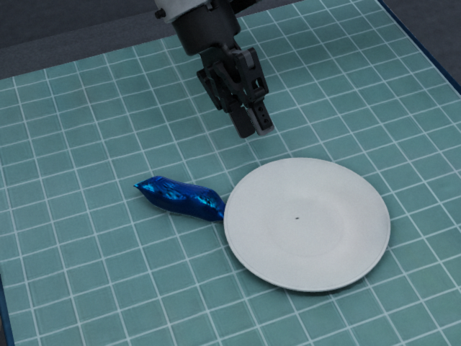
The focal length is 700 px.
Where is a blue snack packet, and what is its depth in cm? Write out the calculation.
Pixel: (204, 202)
Opposite edges: (133, 185), (224, 208)
Span in the image = √((224 - 133)² + (208 - 185)²) = 94 px
True span ≈ 12.0 cm
Distance = focal length × true span / span in the image = 700 × 12.0 / 94 = 89.4 cm
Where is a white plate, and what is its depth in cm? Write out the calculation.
Pixel: (293, 213)
Opposite edges: (224, 224), (390, 224)
Span in the image = 390 - 224 = 166 px
True span ≈ 20.4 cm
Distance = focal length × true span / span in the image = 700 × 20.4 / 166 = 86.0 cm
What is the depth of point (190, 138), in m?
0.991
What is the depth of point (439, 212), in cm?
89.6
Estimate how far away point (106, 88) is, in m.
1.060
